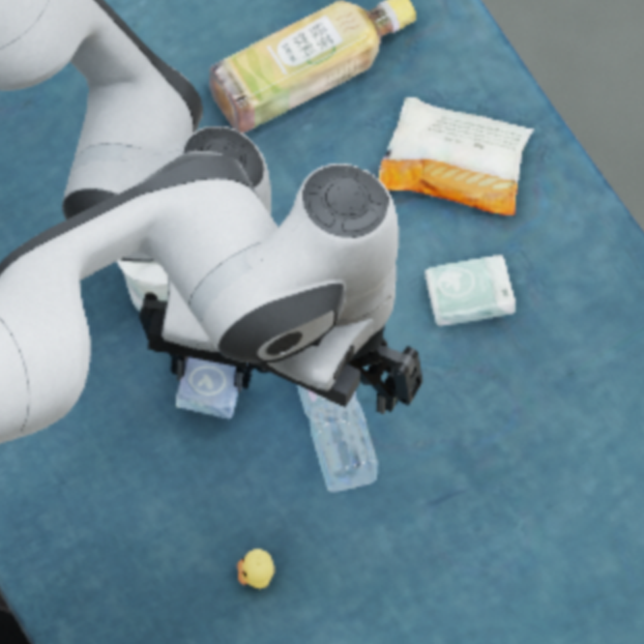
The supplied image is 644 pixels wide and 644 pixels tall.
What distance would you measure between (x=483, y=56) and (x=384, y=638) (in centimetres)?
61.0

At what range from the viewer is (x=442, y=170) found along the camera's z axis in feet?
15.068

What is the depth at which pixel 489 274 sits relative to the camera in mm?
4550

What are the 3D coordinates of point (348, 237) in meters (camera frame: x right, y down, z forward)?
(0.021, -0.067, 3.850)

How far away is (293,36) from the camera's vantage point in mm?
4613

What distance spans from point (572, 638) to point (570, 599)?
0.039 metres

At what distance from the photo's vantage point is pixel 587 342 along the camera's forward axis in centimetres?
454.6

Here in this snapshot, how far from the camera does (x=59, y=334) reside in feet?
12.280

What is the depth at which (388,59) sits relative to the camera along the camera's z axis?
4.673 meters

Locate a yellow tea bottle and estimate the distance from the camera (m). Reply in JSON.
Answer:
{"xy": [322, 65], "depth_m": 4.604}

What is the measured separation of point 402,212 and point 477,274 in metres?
0.104

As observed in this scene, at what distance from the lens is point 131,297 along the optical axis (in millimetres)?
4543

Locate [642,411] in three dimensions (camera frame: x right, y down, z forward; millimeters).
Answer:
(298, 83, 4516)

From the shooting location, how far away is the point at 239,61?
4.601 metres
